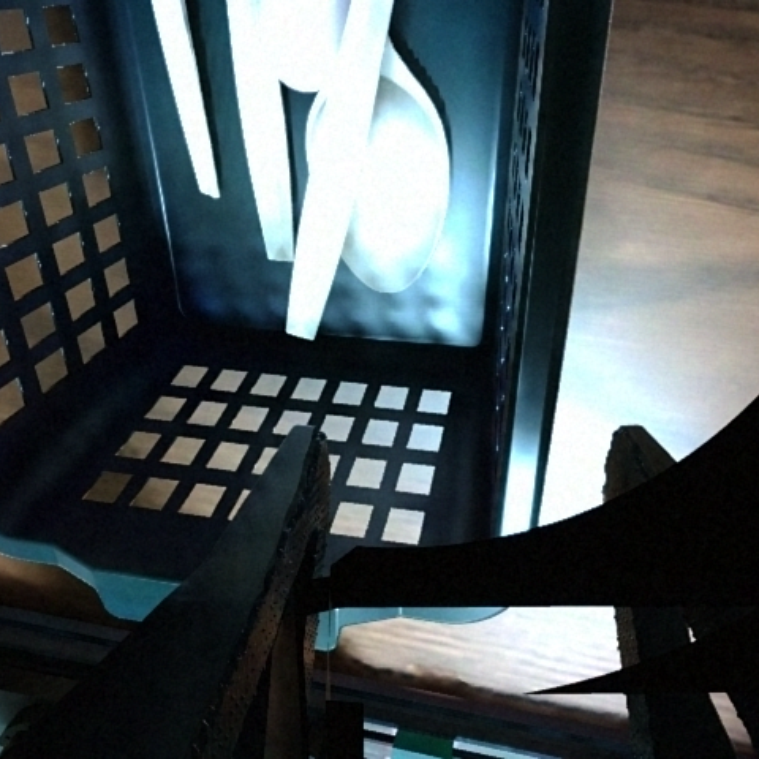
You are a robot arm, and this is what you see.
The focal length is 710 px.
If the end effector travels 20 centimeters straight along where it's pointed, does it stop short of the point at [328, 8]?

No

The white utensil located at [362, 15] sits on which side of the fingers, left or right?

Left

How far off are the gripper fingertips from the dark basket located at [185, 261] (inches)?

5.0 inches

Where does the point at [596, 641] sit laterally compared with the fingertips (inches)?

2.3 inches to the right

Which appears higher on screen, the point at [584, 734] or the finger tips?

The finger tips

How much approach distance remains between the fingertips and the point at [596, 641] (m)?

0.041 meters

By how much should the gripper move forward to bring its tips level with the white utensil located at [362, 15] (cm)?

8.4 centimeters

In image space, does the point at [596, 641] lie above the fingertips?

No

